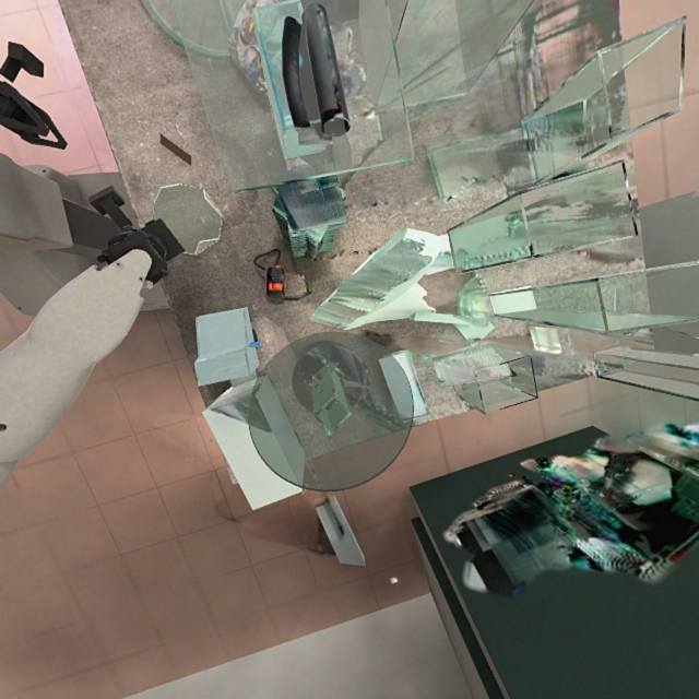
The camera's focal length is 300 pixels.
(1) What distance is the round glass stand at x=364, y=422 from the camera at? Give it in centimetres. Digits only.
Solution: 52.6
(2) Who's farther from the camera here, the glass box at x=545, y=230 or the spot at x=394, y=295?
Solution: glass box at x=545, y=230
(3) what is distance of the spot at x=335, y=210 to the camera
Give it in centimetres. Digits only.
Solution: 49.7
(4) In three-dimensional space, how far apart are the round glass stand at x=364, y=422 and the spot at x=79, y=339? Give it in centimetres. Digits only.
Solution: 43.0
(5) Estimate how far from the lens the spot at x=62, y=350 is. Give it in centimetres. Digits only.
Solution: 40.1
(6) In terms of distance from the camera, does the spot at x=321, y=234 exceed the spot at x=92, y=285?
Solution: yep
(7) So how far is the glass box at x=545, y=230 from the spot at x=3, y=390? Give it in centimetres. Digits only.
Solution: 99.4
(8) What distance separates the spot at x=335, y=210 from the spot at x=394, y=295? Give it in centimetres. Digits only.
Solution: 17.0
